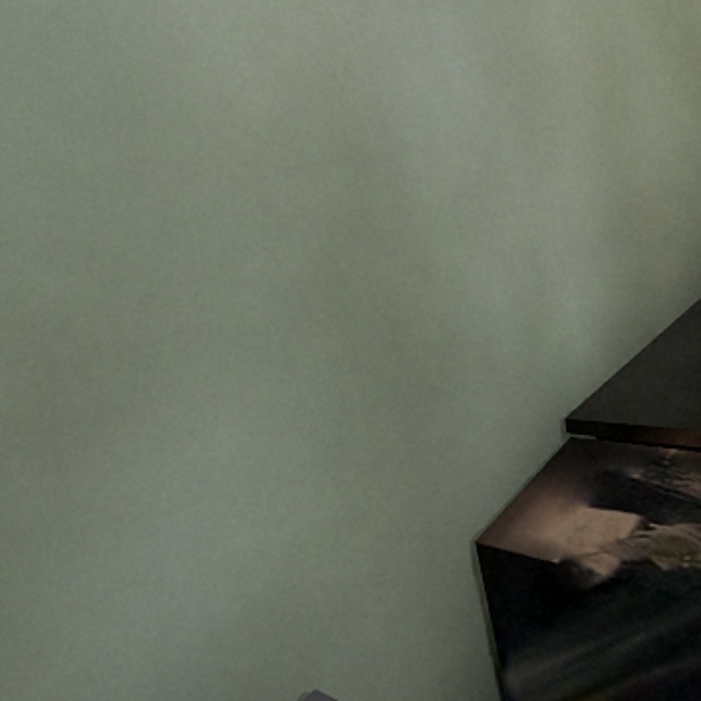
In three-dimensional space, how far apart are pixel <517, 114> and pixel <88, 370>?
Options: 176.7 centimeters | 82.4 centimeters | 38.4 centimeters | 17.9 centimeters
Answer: 82.4 centimeters
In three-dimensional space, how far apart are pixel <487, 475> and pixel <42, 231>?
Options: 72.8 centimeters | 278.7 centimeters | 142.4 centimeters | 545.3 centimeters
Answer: 72.8 centimeters
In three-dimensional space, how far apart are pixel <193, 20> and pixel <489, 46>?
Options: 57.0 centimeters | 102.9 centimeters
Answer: 57.0 centimeters
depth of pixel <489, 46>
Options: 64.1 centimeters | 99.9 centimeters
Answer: 99.9 centimeters
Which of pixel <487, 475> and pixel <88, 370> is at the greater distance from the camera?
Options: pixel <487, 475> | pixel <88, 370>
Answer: pixel <487, 475>
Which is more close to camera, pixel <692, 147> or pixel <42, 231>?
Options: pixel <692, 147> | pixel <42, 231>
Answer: pixel <42, 231>
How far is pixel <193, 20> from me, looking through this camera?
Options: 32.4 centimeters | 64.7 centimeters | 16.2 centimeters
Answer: 64.7 centimeters
